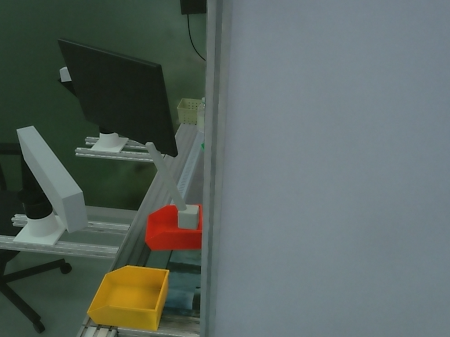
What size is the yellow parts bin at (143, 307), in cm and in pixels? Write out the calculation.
Physical span ≈ 17.6 cm
Opposite edges: (96, 292), (165, 300)
Span in pixels = √((165 - 96)² + (300 - 292)²) = 69 px
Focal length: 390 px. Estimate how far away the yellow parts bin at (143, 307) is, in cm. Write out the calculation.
Distance from the camera = focal length × physical span / span in pixels = 390 × 17.6 / 69 = 99.5 cm
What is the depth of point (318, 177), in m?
0.643
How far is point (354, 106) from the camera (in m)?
0.577
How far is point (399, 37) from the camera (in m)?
0.524
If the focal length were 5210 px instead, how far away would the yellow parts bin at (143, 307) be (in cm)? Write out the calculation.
Distance from the camera = focal length × physical span / span in pixels = 5210 × 17.6 / 69 = 1328.9 cm
